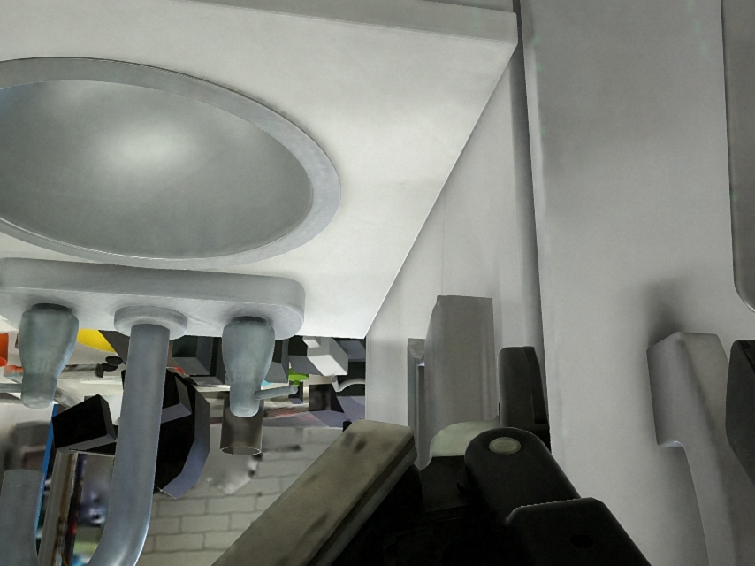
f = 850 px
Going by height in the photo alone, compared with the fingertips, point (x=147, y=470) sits lower.
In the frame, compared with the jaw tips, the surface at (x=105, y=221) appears higher.
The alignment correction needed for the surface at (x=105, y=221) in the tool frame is 19.9 centimeters left and 2.7 centimeters down.
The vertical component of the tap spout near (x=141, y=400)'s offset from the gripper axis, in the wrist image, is 11.3 centimeters down.
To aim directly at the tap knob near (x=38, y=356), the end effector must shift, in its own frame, down.
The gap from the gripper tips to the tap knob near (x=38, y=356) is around 33.1 centimeters.
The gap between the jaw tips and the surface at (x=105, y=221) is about 30.3 centimeters.
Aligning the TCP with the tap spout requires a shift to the left.
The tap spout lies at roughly 41.6 centimeters from the camera.
